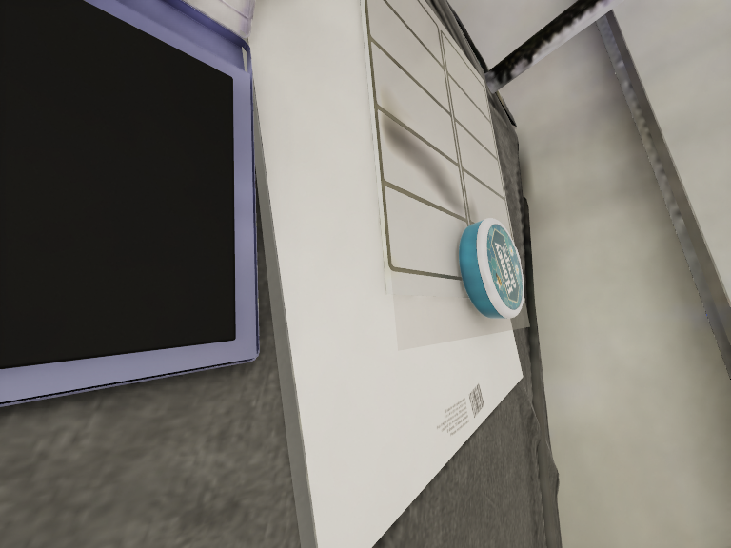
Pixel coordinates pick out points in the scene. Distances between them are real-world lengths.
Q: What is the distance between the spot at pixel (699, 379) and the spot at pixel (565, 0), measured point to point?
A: 589 mm
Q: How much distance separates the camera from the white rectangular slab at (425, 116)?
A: 195 mm
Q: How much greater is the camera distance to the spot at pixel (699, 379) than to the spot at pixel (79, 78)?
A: 144 mm
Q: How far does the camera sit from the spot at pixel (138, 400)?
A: 63 mm
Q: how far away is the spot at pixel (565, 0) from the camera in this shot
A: 429 mm
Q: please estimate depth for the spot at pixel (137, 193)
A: 66 mm
